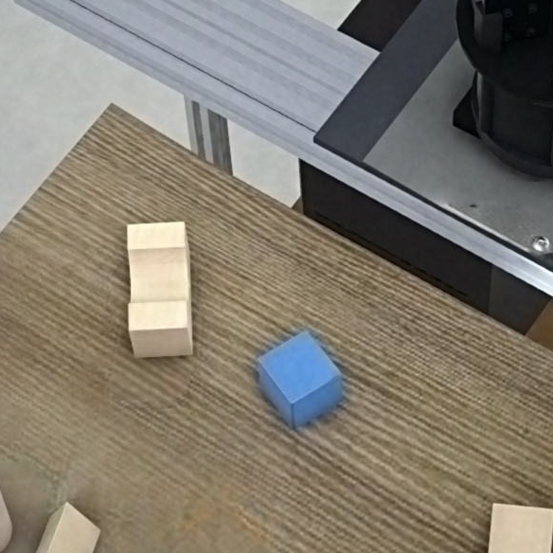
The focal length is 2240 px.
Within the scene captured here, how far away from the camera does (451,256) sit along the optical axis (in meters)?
1.546

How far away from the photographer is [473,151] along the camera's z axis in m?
1.153

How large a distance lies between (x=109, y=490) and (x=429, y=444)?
0.511 ft

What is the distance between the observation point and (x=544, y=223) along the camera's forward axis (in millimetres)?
1129

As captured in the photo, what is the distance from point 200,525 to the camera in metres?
1.066

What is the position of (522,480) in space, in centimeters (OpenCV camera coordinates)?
(11.7, 9.8, 107.1)

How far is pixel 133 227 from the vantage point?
3.662 feet

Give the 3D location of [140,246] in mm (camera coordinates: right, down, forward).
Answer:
(-67, -15, 1110)

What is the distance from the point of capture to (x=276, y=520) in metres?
1.066

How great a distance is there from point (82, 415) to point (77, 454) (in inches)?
0.83

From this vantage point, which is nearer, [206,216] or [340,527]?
[340,527]

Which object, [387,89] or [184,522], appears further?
[387,89]

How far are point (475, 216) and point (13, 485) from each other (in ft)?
0.878

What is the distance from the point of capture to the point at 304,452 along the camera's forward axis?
108.3cm

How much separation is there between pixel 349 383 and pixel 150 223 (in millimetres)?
127

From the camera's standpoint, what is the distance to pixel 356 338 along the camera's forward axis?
1114 mm
